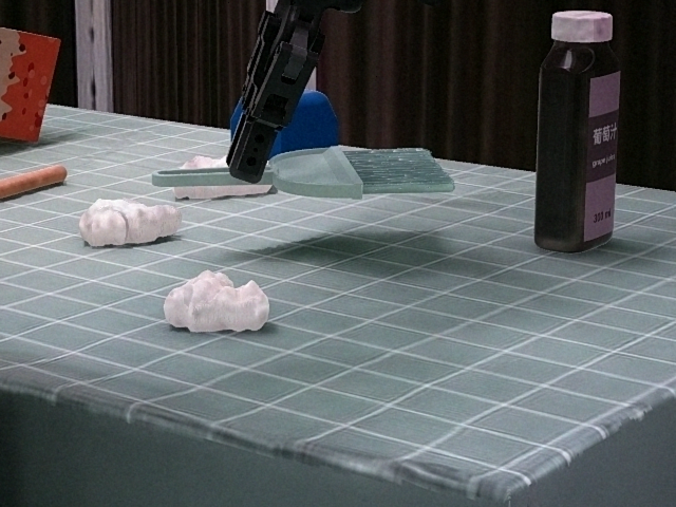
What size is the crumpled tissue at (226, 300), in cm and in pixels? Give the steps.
True size ≈ 6.0 cm
Edge pixels: (164, 302), (268, 299)
Size in pixels = √((268 - 164)² + (302 - 299)²) = 104 px
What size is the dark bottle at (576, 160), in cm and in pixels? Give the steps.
True size ≈ 14.1 cm
Edge pixels: (573, 253), (581, 42)
Size in pixels = √((581 - 573)² + (253 - 42)²) = 211 px
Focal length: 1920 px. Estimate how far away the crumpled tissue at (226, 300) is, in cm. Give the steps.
Depth = focal length × true size / size in pixels = 1920 × 6.0 / 104 = 110.8 cm
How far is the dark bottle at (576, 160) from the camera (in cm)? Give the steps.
Depth = focal length × true size / size in pixels = 1920 × 14.1 / 211 = 128.3 cm
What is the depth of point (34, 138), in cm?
166.1
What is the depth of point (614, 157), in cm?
131.5
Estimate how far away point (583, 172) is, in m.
1.287
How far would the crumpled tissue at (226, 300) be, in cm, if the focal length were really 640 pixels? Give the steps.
Depth = focal length × true size / size in pixels = 640 × 6.0 / 104 = 36.9 cm
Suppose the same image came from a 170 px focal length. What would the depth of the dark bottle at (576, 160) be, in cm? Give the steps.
Depth = focal length × true size / size in pixels = 170 × 14.1 / 211 = 11.4 cm
